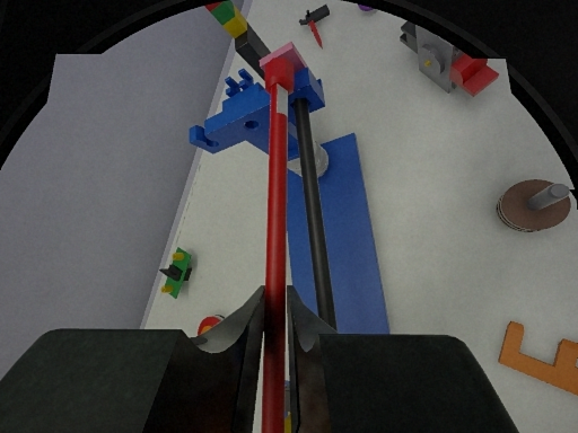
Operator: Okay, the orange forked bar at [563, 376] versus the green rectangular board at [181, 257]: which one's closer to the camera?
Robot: The orange forked bar.
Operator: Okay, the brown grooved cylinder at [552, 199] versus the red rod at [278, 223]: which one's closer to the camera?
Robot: The red rod.
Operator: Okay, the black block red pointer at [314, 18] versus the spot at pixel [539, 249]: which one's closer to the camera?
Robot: The spot at pixel [539, 249].
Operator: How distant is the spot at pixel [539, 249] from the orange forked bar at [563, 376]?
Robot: 11.0 cm.
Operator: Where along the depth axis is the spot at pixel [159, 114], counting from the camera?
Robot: 48.7 cm.
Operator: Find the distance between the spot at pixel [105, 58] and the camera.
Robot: 39.7 cm.
